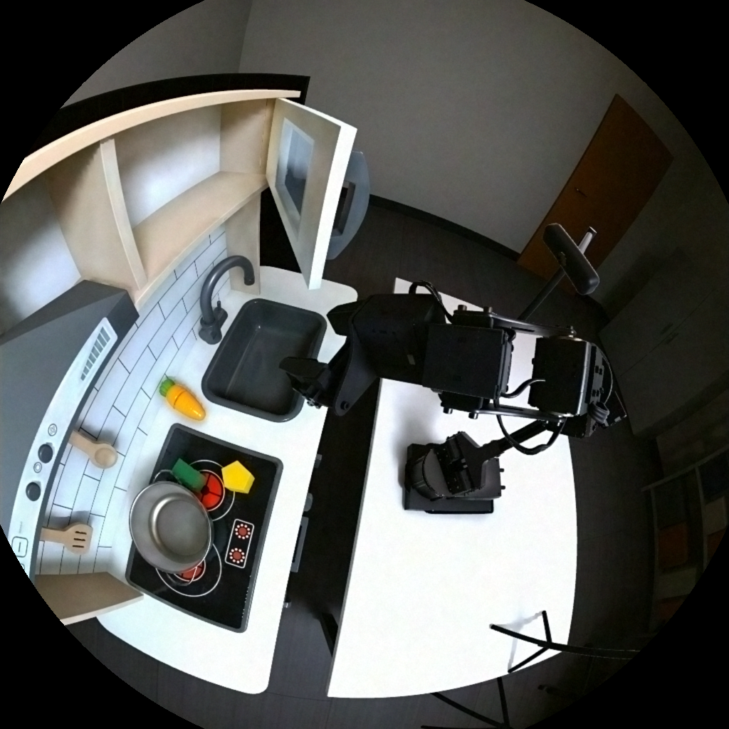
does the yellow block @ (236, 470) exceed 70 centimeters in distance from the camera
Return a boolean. False
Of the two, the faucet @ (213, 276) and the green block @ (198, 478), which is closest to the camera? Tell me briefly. The green block is nearer.
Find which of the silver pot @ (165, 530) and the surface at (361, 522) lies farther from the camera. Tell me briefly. The surface at (361, 522) is the more distant one.
